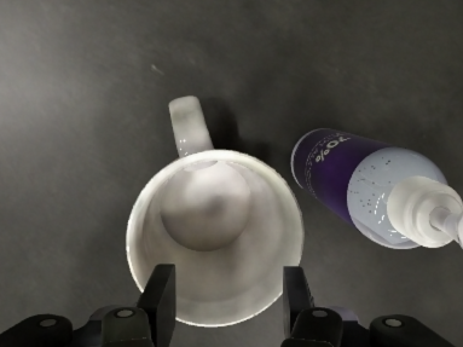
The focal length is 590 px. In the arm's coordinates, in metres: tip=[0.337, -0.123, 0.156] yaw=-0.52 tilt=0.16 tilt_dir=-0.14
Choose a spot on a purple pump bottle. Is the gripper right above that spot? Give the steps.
Purple pump bottle: at (401, 185)
Where the gripper would land: (199, 193)
Gap right in the picture ≈ 0.078 m
Gap up in the picture ≈ 0.029 m
Picture right, in the arm's axes = (cos(yaw), sin(yaw)) = (cos(-0.52), sin(-0.52)) = (0.868, -0.497)
Picture up, in the arm's axes = (-sin(yaw), cos(yaw)) = (0.497, 0.868)
Move = gap right × picture right + gap up × picture up = 0.078 × (0.868, -0.497) + 0.029 × (0.497, 0.868) = (0.082, -0.014) m
New position = tip + move = (0.337, -0.123) + (0.082, -0.014) = (0.419, -0.137) m
Length of the move = √(0.082² + (-0.014)²) = 0.083 m
Lined up (within 0.02 m)? 0.083 ≥ 0.02, so no
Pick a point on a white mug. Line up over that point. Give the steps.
White mug: at (231, 262)
Where the gripper would land: (199, 193)
Gap right in the picture ≈ 0.019 m
Gap up in the picture ≈ -0.041 m
Picture right, in the arm's axes = (cos(yaw), sin(yaw)) = (cos(-0.52), sin(-0.52)) = (0.868, -0.497)
Picture up, in the arm's axes = (-sin(yaw), cos(yaw)) = (0.497, 0.868)
Move = gap right × picture right + gap up × picture up = 0.019 × (0.868, -0.497) + (-0.041) × (0.497, 0.868) = (-0.004, -0.045) m
New position = tip + move = (0.337, -0.123) + (-0.004, -0.045) = (0.333, -0.168) m
Length of the move = √((-0.004)² + (-0.045)²) = 0.045 m
Lined up before the move (within 0.02 m)? 0.045 ≥ 0.02, so no
